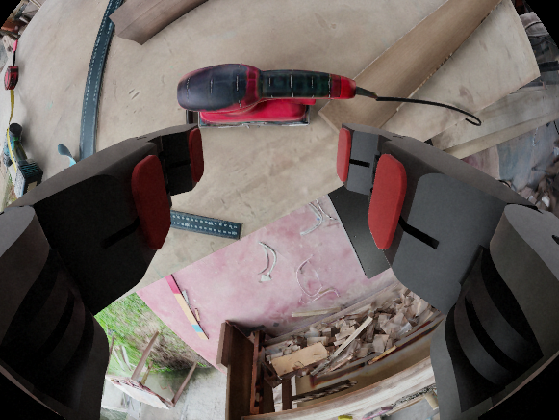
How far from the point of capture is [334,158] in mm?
400

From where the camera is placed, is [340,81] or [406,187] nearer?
[406,187]

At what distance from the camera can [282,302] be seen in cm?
152.4

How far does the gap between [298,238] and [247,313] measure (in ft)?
2.375

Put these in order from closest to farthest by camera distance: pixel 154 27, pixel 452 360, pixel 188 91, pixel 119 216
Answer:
1. pixel 452 360
2. pixel 119 216
3. pixel 188 91
4. pixel 154 27

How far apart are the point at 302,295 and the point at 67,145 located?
152.6cm

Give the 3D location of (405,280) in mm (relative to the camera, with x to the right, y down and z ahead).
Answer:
(44, 24, 68)

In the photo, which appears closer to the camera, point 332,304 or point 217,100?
point 217,100

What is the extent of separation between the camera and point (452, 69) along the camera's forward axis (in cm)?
33.1

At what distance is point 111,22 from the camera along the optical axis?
273 mm

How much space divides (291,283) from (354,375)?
1.006m

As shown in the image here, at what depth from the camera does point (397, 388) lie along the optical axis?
2.522 ft

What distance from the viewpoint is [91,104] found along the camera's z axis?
33.5cm

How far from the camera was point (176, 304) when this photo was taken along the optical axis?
5.024ft

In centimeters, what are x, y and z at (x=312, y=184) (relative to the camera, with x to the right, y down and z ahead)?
(6.1, -4.7, 41.5)

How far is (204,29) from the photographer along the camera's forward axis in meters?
0.309

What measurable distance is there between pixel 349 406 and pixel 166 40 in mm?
1507
